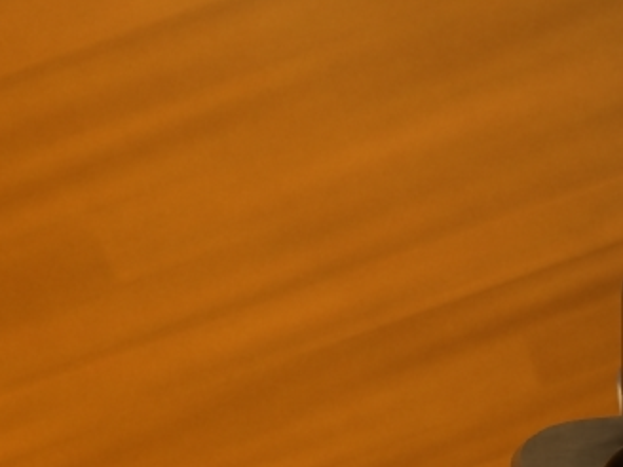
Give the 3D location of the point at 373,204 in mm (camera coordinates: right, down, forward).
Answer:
(41, -20, 1181)

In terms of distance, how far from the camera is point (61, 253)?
3.825 ft

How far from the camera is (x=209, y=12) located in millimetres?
1074

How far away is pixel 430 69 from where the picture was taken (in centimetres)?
112.3

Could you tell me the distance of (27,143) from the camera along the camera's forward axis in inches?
43.74

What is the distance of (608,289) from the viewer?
49.63 inches

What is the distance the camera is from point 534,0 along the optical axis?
1.10m

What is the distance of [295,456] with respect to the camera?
1.31 meters

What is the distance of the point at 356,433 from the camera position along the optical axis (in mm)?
1307

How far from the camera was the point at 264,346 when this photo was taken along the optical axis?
1.24 meters
